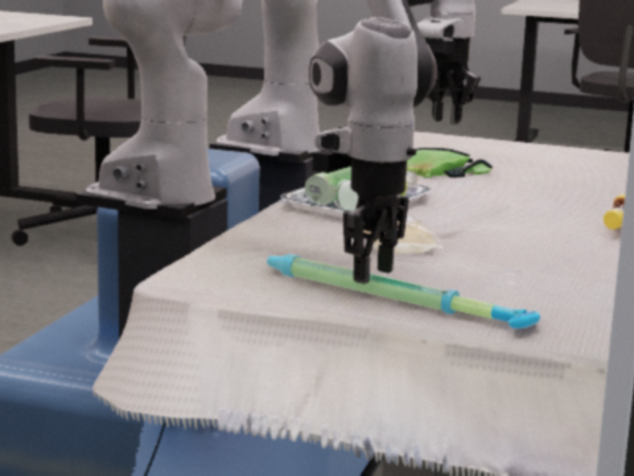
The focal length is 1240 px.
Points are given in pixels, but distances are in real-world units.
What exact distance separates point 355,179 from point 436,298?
0.191m

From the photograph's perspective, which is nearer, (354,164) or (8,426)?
(354,164)

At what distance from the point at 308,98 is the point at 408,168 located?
0.264 meters

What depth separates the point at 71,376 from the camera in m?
2.299

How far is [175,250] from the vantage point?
2.108 m

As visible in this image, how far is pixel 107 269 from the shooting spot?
237.4 centimetres

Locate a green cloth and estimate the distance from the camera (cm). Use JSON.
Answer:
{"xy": [436, 164], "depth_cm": 242.7}

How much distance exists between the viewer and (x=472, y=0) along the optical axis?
2.411 m

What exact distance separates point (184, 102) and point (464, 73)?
63.6 cm

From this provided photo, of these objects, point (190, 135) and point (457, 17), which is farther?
point (457, 17)

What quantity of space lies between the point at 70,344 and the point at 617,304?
1851mm

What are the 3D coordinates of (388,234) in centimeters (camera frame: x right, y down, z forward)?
(10.0, -0.5, 172.9)

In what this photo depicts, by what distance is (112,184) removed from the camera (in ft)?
7.031

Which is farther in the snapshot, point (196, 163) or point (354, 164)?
point (196, 163)

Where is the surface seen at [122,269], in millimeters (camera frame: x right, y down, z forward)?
(-337, 54, 2158)

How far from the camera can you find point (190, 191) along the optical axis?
210.6 cm

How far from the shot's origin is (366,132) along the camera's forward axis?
1617 millimetres

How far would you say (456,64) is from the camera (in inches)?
96.16
